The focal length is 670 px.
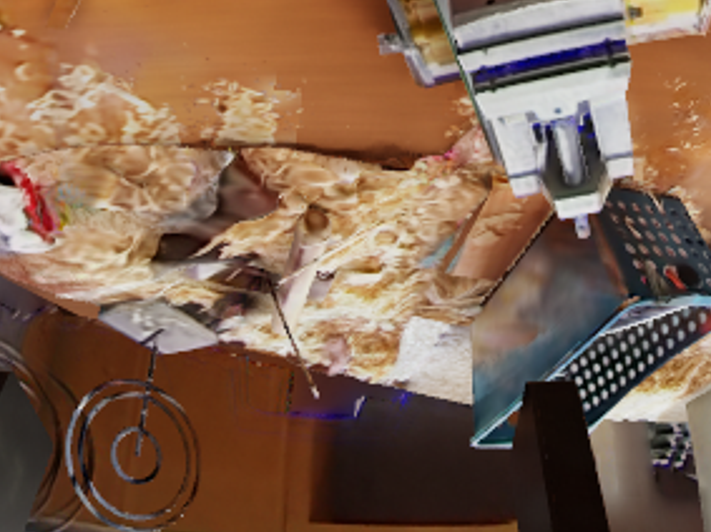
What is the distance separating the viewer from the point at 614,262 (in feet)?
1.528

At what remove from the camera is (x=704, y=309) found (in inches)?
20.43

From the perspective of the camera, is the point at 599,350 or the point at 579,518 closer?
the point at 579,518

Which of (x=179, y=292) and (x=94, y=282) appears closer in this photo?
(x=94, y=282)

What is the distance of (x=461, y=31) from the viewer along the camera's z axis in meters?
0.274

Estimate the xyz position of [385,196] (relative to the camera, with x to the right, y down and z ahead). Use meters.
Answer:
(0.025, -0.057, 0.546)

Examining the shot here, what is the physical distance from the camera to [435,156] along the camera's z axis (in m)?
0.518

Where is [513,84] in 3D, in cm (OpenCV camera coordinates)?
(7.3, -8.4, 29.5)

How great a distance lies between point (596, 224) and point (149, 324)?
0.504 meters

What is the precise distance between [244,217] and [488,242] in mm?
211

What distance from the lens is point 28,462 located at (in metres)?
0.106

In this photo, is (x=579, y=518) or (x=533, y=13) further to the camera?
(x=533, y=13)

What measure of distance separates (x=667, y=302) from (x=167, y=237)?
0.420 m

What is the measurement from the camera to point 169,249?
58.4 centimetres

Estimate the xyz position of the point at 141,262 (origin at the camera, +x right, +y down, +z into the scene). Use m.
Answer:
(-0.195, -0.003, 0.589)

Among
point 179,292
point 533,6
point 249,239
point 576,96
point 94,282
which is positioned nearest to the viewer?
point 533,6

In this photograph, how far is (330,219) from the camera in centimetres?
55.8

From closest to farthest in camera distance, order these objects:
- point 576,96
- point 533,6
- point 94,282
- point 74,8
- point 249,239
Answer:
point 533,6
point 576,96
point 74,8
point 249,239
point 94,282

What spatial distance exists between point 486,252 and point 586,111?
0.232m

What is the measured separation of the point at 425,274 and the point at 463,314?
8.7cm

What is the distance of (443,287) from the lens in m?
0.654

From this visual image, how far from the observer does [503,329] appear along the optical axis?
615mm

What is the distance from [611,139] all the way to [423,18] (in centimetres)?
12.6
